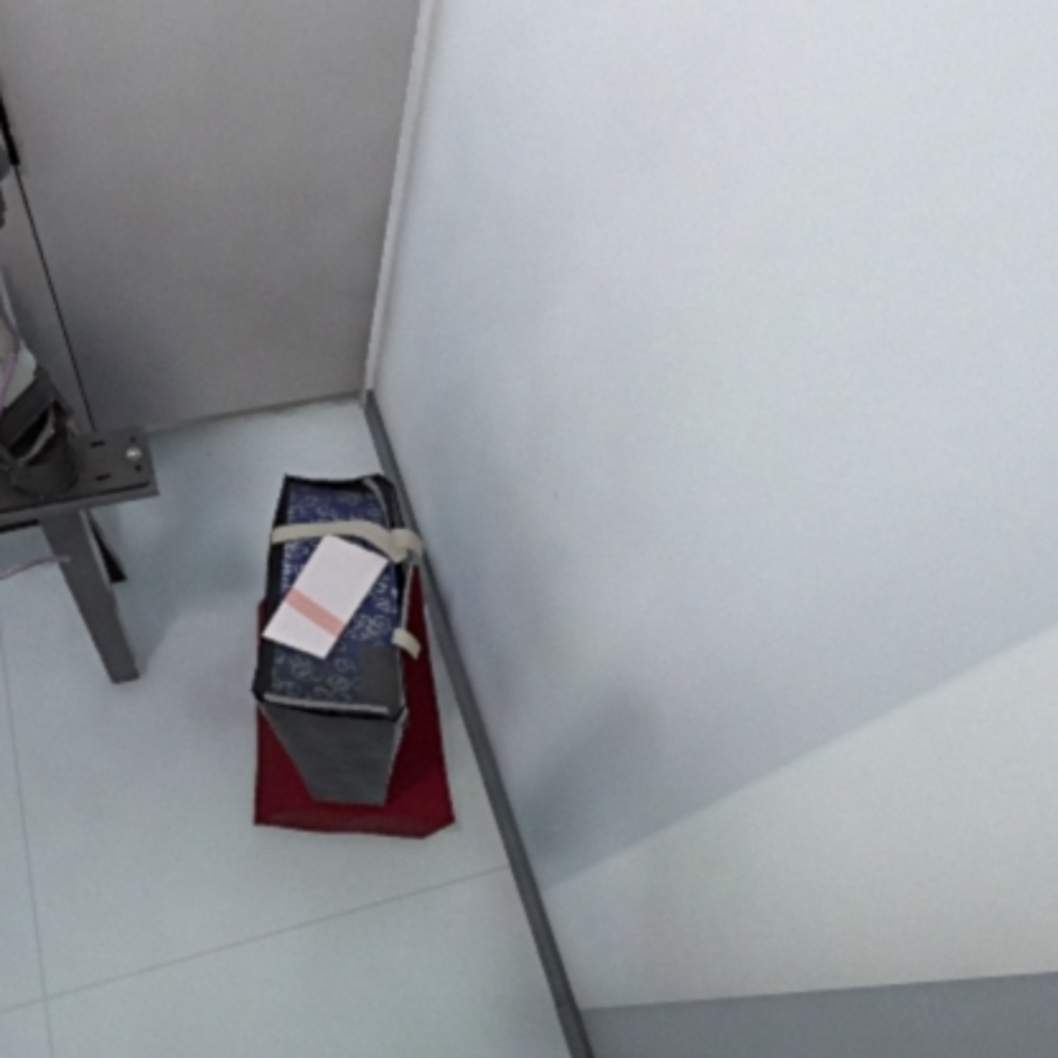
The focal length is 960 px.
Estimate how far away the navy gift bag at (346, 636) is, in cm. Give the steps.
Actual size ≈ 17.8 cm
Edges: (265, 626), (419, 646)
Size in pixels = √((419 − 265)² + (646 − 626)²) = 155 px
Depth = focal length × actual size / size in pixels = 960 × 17.8 / 155 = 110.2 cm
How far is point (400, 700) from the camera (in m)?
1.095
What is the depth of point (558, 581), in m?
1.051
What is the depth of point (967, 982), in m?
0.567
